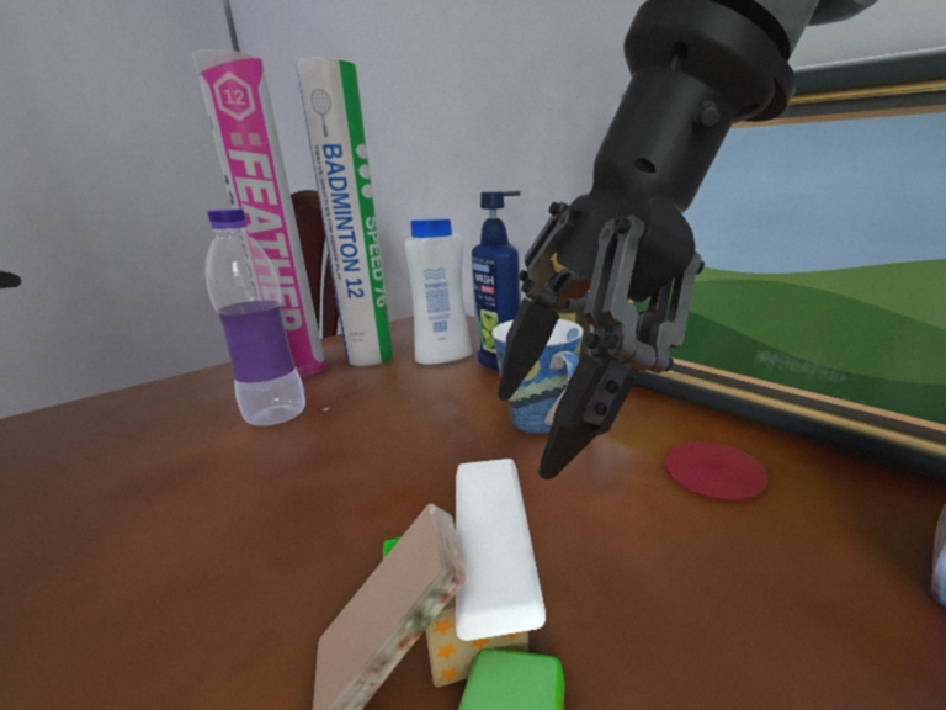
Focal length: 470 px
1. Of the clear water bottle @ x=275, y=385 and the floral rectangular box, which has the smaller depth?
floral rectangular box
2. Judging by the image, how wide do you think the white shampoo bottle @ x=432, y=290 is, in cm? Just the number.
6.7
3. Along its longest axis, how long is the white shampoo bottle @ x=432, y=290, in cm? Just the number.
20.1
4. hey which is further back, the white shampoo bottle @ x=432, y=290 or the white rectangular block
white shampoo bottle
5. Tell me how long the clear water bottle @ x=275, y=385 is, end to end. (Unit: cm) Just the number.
21.4
